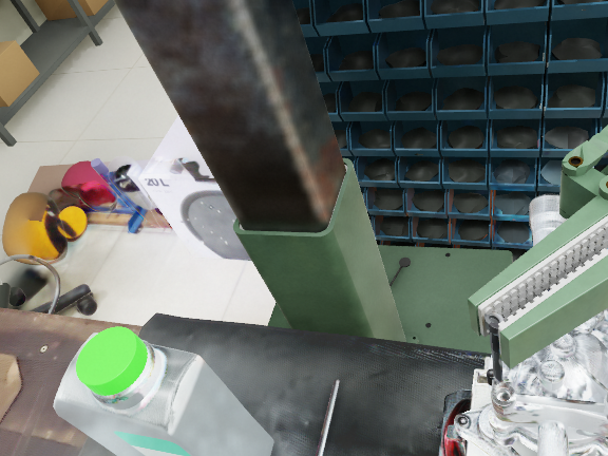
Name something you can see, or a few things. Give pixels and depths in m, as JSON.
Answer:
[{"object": "silver hex key", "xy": [333, 399], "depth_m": 0.528}, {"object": "green bottle cap", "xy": [103, 357], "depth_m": 0.366}]

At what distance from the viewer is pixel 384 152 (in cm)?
128.5

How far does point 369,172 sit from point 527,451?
3.743 ft

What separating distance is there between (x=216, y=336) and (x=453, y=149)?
0.78 metres

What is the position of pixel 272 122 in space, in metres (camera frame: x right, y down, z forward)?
(-0.033, -0.111, 0.591)

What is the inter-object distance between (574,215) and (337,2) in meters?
1.02

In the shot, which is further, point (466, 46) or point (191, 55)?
point (466, 46)

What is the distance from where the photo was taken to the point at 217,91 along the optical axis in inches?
22.73

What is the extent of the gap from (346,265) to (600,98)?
0.64 meters

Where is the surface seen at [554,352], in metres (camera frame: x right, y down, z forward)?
(0.117, 0.058, 0.253)

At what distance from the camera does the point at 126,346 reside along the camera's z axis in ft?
1.20

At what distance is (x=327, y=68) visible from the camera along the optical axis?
1.17 metres

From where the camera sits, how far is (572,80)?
1.09 meters

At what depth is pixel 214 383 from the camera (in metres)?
0.42

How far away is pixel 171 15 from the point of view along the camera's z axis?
1.707ft

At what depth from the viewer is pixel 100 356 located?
0.37m

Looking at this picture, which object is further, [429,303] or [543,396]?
[429,303]

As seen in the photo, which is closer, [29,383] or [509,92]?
[29,383]
